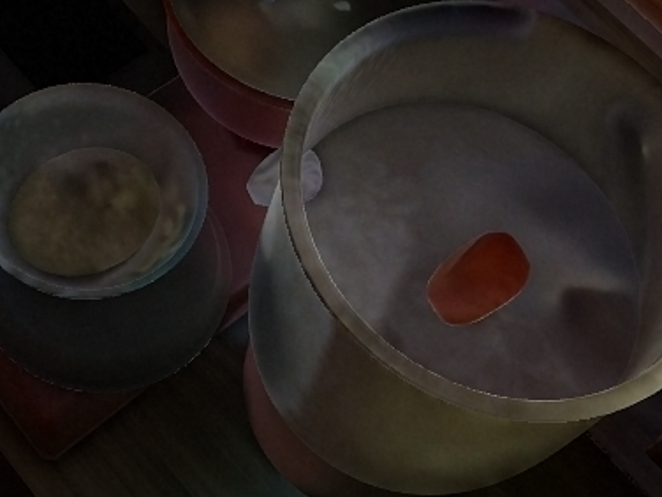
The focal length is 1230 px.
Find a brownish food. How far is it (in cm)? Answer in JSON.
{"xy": [115, 194], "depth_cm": 109.8}
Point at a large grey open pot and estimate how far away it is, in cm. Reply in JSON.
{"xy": [319, 376], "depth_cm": 94.0}
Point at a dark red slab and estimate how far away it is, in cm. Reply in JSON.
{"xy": [57, 423], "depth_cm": 108.9}
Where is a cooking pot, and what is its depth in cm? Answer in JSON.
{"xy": [224, 103], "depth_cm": 114.7}
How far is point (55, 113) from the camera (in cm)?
111.9
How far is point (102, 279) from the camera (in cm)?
108.5
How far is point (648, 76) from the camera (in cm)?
98.7
